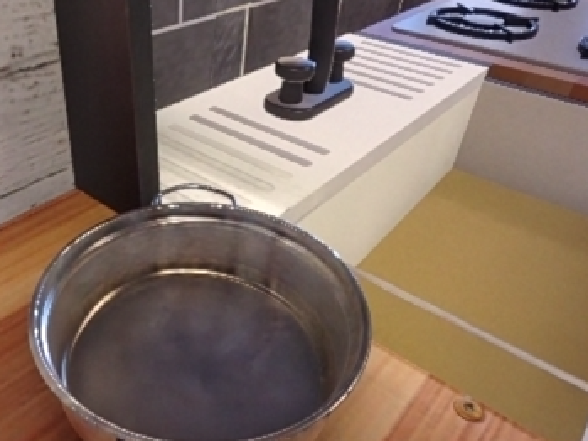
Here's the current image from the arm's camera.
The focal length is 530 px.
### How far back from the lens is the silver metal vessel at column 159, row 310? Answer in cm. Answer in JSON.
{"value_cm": 18.1}

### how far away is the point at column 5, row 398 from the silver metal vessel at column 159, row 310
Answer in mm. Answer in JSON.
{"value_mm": 57}

